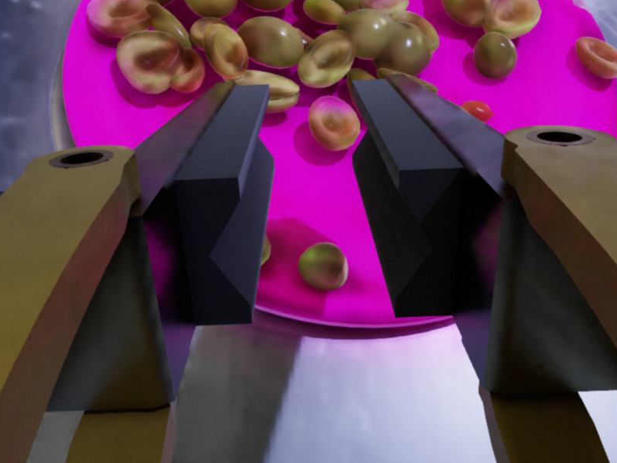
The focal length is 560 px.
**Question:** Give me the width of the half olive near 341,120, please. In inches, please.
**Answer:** about 0.7in

